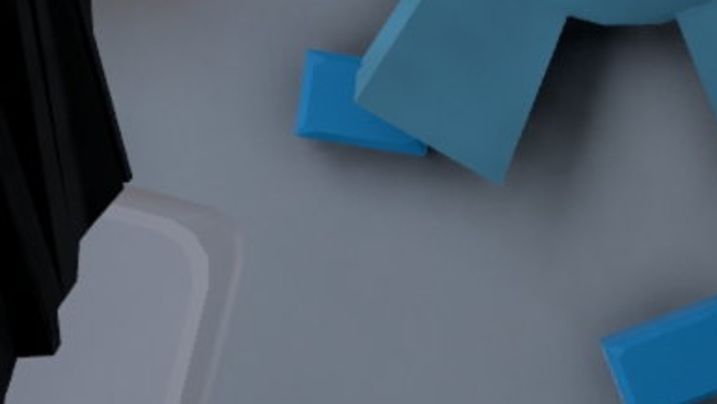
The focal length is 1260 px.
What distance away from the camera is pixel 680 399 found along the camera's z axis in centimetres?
13.0

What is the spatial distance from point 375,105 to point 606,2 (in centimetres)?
2.6

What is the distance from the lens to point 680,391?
130 millimetres

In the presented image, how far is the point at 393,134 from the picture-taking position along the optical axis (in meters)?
0.13

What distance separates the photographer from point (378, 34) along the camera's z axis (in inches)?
5.19

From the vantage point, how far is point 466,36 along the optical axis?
0.423 ft

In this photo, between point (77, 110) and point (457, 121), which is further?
point (457, 121)

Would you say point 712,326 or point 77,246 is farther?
point 712,326

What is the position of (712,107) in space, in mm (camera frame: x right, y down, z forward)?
(36, -10, 128)

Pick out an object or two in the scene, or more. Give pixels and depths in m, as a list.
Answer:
- toy fish (503, 6): 0.129 m

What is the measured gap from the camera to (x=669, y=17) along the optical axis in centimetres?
12.9

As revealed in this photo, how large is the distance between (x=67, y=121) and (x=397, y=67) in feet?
0.19

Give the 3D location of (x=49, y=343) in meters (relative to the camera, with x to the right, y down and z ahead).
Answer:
(-0.017, 0.008, 0.069)

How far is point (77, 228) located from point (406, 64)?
2.27 inches

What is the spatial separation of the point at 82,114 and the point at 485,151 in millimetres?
57

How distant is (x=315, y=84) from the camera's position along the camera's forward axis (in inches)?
5.19

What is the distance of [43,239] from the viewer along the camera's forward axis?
0.07 meters
